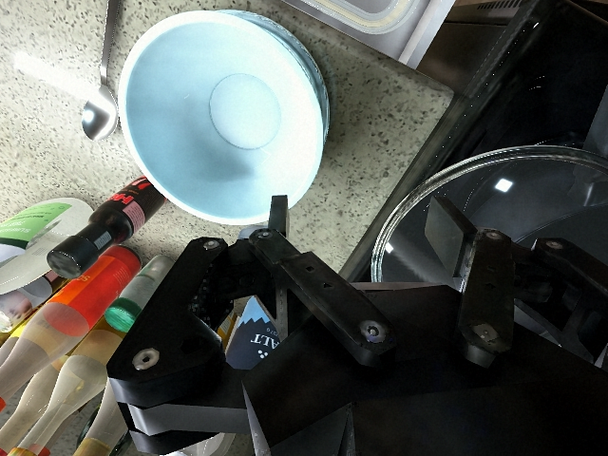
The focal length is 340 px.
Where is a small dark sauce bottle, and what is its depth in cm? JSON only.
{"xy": [123, 210], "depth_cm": 36.9}
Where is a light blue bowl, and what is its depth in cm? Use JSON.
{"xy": [234, 80], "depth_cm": 35.5}
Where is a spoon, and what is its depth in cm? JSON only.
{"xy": [99, 103], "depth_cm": 39.5}
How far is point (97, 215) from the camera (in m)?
0.36
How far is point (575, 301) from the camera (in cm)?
11.4
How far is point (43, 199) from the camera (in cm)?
48.4
